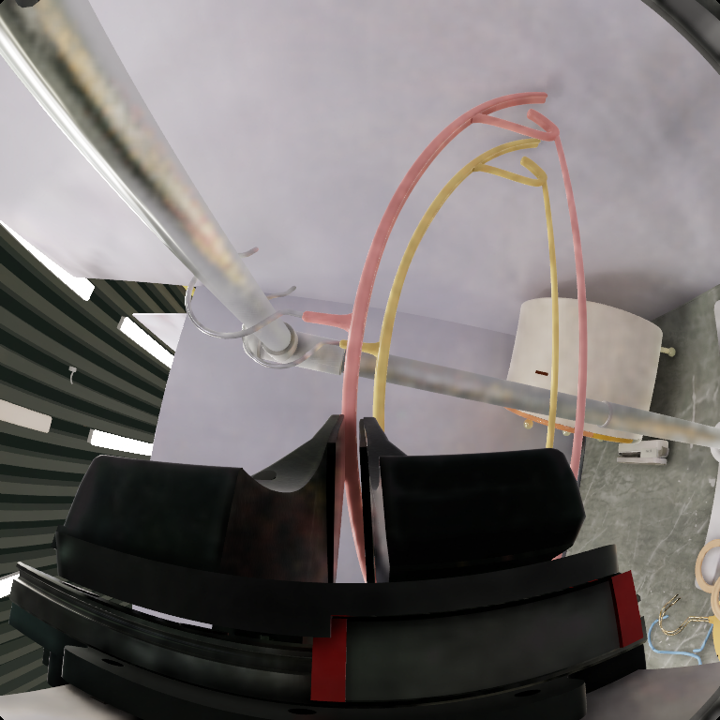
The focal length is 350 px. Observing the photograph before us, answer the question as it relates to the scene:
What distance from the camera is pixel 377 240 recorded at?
15.7cm

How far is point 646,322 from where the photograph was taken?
35.1cm

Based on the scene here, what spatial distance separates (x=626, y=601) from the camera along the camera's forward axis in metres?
0.020

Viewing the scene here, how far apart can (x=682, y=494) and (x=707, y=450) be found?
73 mm

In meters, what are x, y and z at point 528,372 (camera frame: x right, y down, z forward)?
(0.230, 0.017, 0.440)

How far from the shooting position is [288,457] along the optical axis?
0.296ft

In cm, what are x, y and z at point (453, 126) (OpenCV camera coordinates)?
(5.6, -14.1, 17.3)

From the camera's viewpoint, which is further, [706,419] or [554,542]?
[706,419]

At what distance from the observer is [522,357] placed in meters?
0.461

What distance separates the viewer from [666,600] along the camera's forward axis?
26.1 cm

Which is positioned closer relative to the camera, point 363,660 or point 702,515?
point 363,660

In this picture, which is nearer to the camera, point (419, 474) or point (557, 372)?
point (419, 474)

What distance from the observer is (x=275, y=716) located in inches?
0.65

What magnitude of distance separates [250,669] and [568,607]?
30mm

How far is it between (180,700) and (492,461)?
0.121 feet

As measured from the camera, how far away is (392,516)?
0.094 ft

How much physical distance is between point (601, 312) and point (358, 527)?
40.2 cm
